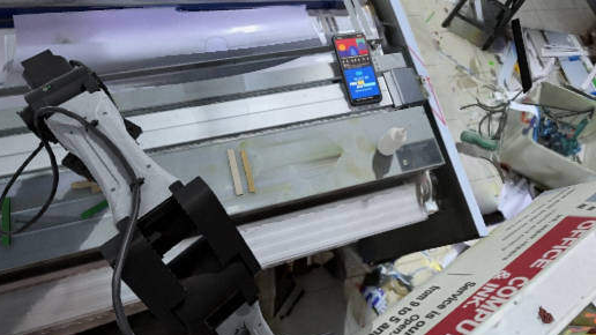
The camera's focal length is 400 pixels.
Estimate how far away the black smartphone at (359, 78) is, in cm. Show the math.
Real span ≈ 16.5 cm
Endpoints: (347, 33), (367, 105)
Span in the image = √((367 − 347)² + (105 − 33)²) = 75 px
Distance from the camera = focal length × real span / span in the image = 400 × 16.5 / 75 = 88.0 cm
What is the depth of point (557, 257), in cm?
128.1
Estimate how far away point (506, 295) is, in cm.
122.6
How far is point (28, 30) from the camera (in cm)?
81.6
